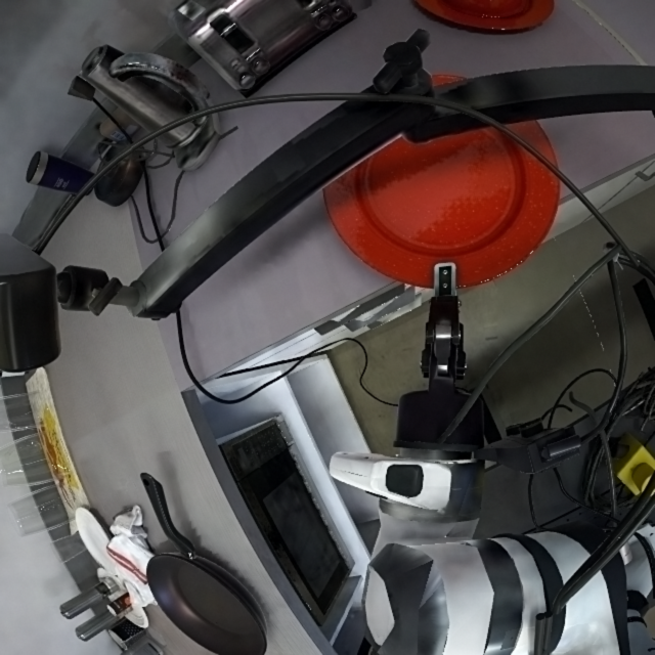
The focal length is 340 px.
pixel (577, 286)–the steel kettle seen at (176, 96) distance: 59 cm
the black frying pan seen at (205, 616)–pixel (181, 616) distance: 6 cm
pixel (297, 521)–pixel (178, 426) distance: 41 cm
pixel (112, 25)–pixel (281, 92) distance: 40 cm
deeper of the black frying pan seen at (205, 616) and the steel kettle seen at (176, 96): the black frying pan
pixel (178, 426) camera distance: 55 cm
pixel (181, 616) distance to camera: 54 cm
